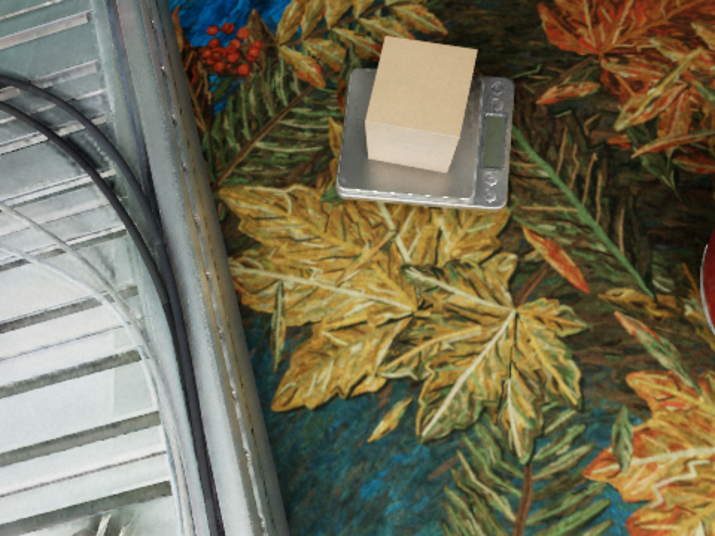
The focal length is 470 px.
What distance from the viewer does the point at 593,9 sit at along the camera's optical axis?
0.385 metres

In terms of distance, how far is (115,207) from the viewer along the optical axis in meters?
0.293

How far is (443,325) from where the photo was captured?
34.9 cm

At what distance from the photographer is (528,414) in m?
0.336

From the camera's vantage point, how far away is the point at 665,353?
33.8cm

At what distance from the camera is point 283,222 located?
368 mm

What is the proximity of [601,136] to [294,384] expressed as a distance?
0.977 ft

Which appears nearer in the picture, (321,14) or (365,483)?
(365,483)

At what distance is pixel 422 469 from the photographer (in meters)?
0.333

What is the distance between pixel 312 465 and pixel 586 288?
0.235 meters

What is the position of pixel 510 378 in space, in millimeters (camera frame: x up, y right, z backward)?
(-79, 108, -340)

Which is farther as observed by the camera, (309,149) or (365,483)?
(309,149)

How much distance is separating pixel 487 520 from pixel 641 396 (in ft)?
0.445

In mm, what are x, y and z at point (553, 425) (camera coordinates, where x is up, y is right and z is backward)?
(-109, 135, -333)

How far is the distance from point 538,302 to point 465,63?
174mm

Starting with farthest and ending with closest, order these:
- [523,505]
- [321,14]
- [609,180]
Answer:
1. [321,14]
2. [609,180]
3. [523,505]

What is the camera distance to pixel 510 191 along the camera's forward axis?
1.193ft
